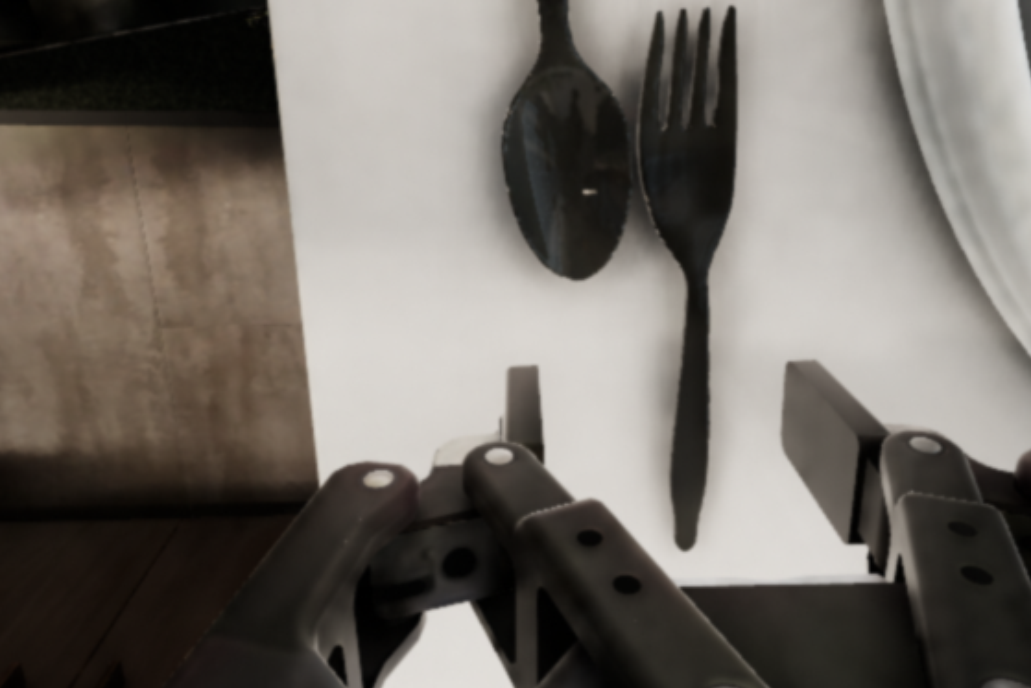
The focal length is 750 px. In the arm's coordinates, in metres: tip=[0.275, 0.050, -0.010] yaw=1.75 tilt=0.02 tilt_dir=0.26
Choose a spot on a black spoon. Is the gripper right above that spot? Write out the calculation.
Black spoon: at (583, 144)
Where the gripper would land: (628, 343)
Gap right in the picture: about -0.013 m
Gap up in the picture: about 0.052 m
Picture right, in the arm's axes = (cos(yaw), sin(yaw)) = (cos(1.75), sin(1.75)) = (-0.178, 0.984)
Picture up, in the arm's axes = (-sin(yaw), cos(yaw)) = (-0.984, -0.178)
Move = gap right * picture right + gap up * picture up = -0.013 * (-0.178, 0.984) + 0.052 * (-0.984, -0.178) = (-0.049, -0.022) m
Target = tip + move = (0.275, 0.050) + (-0.049, -0.022) = (0.226, 0.028) m
Distance to move = sqrt((-0.049)^2 + (-0.022)^2) = 0.054 m
Lined up (within 0.02 m)? 0.054 >= 0.02, so no
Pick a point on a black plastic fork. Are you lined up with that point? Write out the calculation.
Black plastic fork: at (699, 207)
Where the gripper would land: (628, 343)
Gap right in the picture: about 0.015 m
Gap up in the picture: about 0.037 m
Picture right, in the arm's axes = (cos(yaw), sin(yaw)) = (cos(1.75), sin(1.75)) = (-0.178, 0.984)
Picture up, in the arm's axes = (-sin(yaw), cos(yaw)) = (-0.984, -0.178)
Move = gap right * picture right + gap up * picture up = 0.015 * (-0.178, 0.984) + 0.037 * (-0.984, -0.178) = (-0.039, 0.008) m
Target = tip + move = (0.275, 0.050) + (-0.039, 0.008) = (0.236, 0.058) m
Distance to move = sqrt((-0.039)^2 + 0.008^2) = 0.040 m
Lined up (within 0.02 m)? 0.040 >= 0.02, so no
